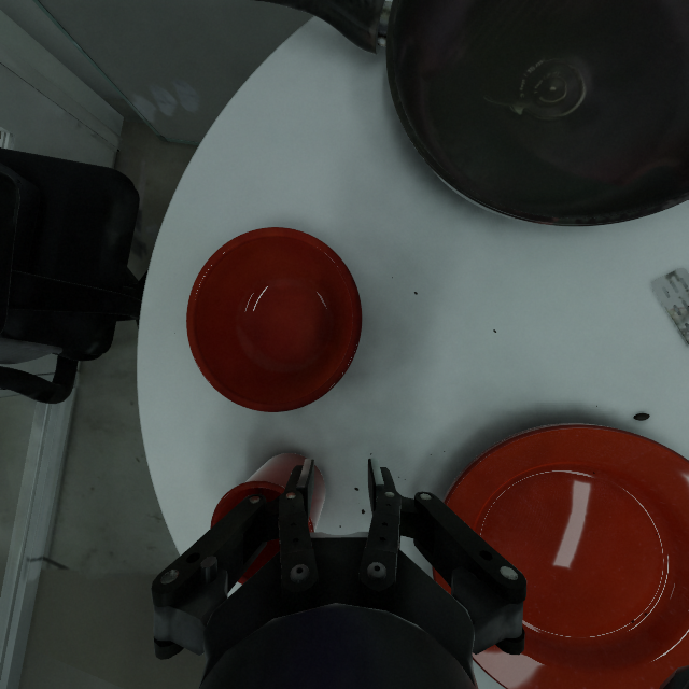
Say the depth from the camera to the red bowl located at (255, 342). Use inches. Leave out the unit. 12.4
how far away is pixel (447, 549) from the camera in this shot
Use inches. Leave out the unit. 4.9
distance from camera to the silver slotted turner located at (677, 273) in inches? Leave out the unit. 10.4
